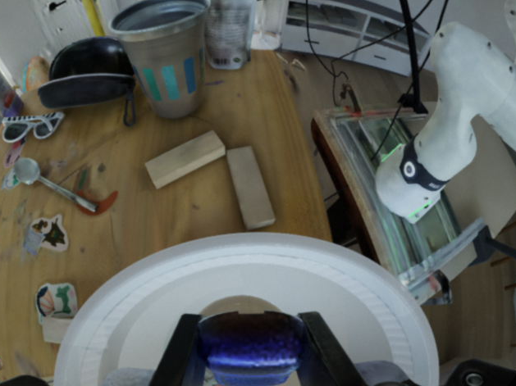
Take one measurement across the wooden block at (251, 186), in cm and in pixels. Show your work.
Real span ~ 2.6 cm
Opposite edges: (235, 191), (263, 183)
Apparent span = sqrt((263 - 235)**2 + (191 - 183)**2) = 29 px
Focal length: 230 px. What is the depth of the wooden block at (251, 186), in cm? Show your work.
Distance from the camera = focal length * real span / apparent span = 230 * 2.6 / 29 = 20.6 cm
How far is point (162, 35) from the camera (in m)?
0.150
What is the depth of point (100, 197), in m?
0.209
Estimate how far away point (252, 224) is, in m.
0.186
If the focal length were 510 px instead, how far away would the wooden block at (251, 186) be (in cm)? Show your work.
Distance from the camera = focal length * real span / apparent span = 510 * 2.6 / 29 = 45.7 cm
